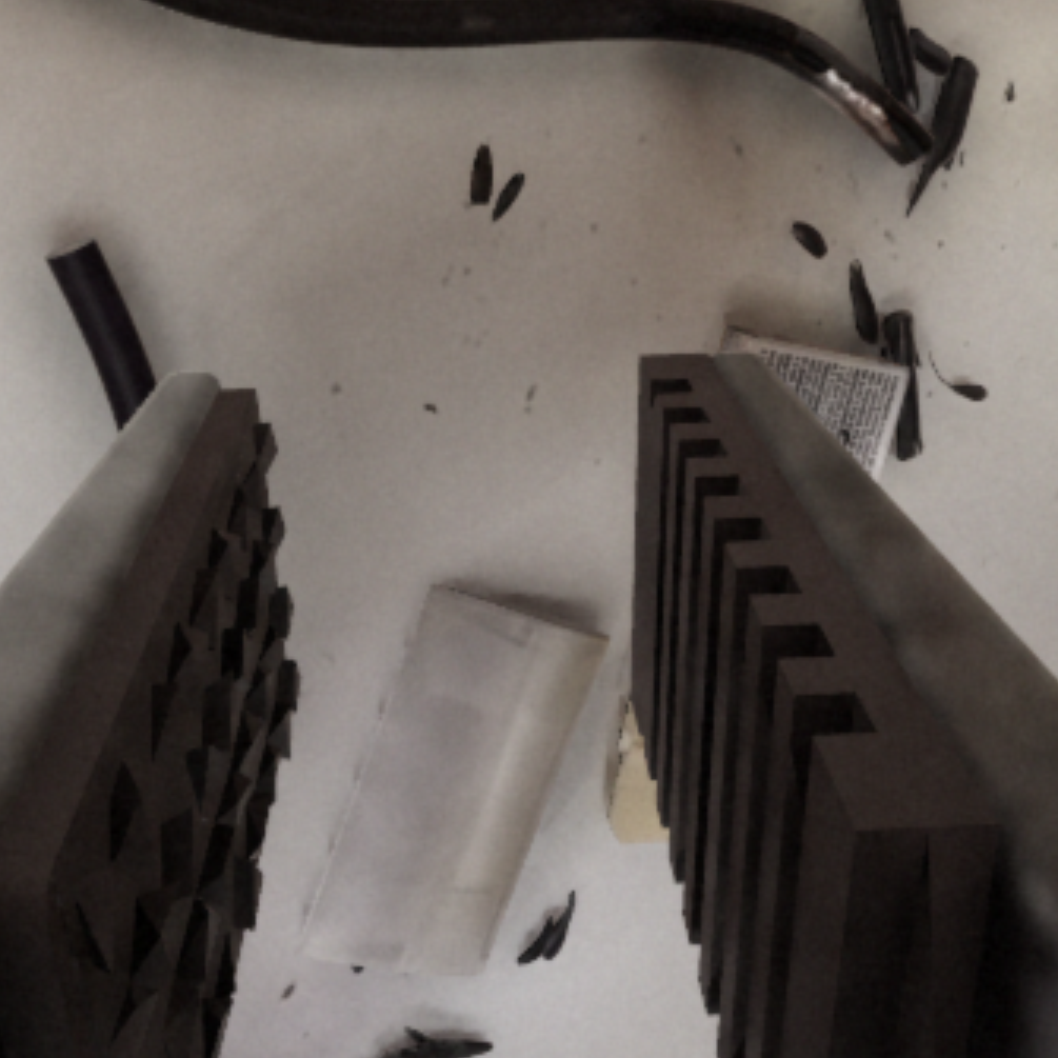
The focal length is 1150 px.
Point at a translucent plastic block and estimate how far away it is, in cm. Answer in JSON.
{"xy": [462, 832], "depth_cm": 14.0}
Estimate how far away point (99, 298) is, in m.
0.105
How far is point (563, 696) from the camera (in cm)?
14.1
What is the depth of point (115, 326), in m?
0.107
